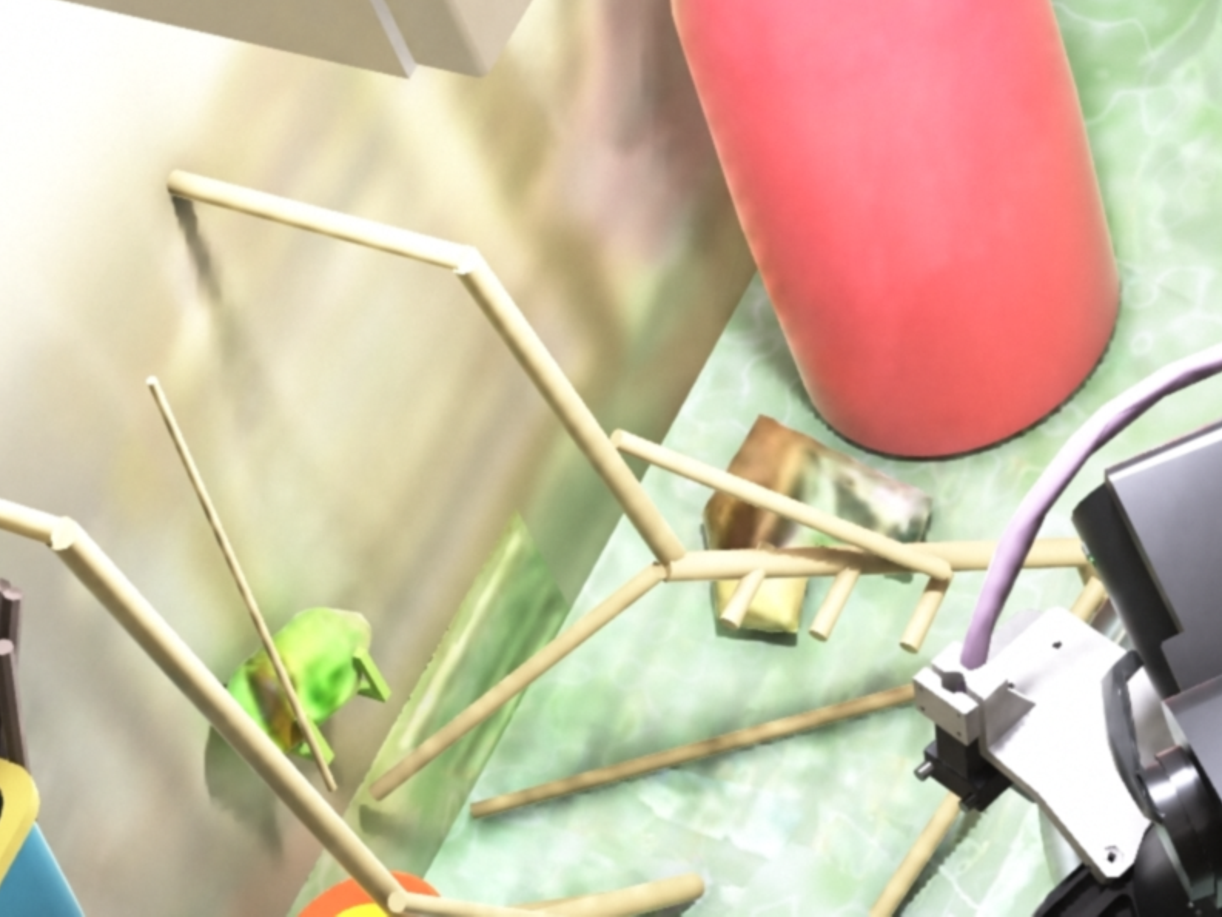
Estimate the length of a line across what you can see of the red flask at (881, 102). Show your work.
Physical size: about 12.5 cm
Endpoints: (716, 151), (1064, 49)
Size in pixels = sqrt((1064 - 716)^2 + (151 - 49)^2) = 363 px
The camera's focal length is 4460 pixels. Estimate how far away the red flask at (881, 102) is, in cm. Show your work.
Depth = focal length * physical size / size in pixels = 4460 * 12.5 / 363 = 153.6 cm
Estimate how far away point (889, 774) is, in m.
1.57
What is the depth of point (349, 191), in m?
1.47
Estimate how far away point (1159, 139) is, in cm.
169.9
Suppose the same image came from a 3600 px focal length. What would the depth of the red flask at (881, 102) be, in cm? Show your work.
Depth = focal length * physical size / size in pixels = 3600 * 12.5 / 363 = 124.0 cm
